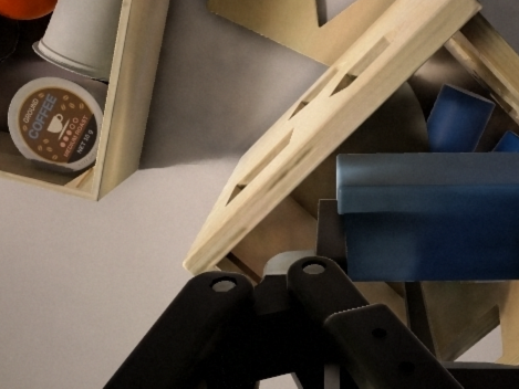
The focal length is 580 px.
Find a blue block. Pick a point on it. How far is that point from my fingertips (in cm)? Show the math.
Where the fingertips would meet: at (434, 226), depth ≈ 17.2 cm
Blue block: at (499, 235), depth ≈ 15.6 cm
Forward = object depth - fingertip depth = 15.6 - 17.2 = -1.6 cm
Right of the fingertips ≈ 1.5 cm
Down from the fingertips ≈ 0.1 cm
Total distance = sqrt(forward^2 + right^2 + down^2) = sqrt((-1.6)^2 + 1.5^2 + 0.1^2) = 2.2 cm
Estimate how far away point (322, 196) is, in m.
0.338
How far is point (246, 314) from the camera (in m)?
0.113
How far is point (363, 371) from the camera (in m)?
0.088
